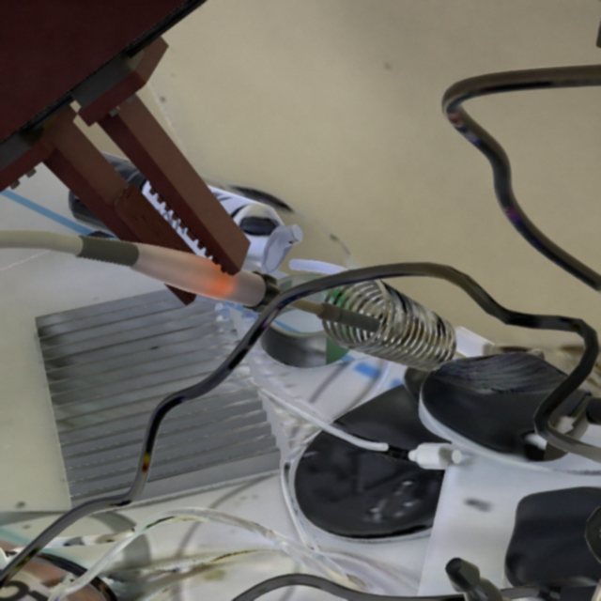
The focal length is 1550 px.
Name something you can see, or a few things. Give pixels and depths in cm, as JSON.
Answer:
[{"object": "soldering iron", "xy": [194, 271], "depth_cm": 54.1}]

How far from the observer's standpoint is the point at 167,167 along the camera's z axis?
1.773 ft

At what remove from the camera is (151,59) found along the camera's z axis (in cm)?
52.5

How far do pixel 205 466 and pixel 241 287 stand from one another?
0.441 ft

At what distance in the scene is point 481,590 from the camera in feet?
1.66

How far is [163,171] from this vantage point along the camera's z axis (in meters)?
0.54

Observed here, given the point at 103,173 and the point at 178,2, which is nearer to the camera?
the point at 178,2

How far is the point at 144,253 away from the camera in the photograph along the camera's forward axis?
1.710ft

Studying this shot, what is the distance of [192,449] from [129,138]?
0.20 metres

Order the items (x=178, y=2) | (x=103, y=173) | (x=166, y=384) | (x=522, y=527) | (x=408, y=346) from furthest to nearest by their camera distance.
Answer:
(x=166, y=384)
(x=408, y=346)
(x=522, y=527)
(x=103, y=173)
(x=178, y=2)

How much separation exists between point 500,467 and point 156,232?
0.19 metres

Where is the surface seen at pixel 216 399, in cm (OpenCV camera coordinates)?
(-3.8, 4.5, 70.6)

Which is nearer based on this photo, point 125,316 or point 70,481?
point 70,481

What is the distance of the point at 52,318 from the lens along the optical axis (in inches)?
29.64

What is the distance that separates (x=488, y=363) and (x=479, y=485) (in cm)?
5.6

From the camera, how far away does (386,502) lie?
2.184 ft

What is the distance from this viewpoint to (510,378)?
0.67 metres

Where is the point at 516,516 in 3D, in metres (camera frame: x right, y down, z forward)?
(0.085, 0.085, 0.613)
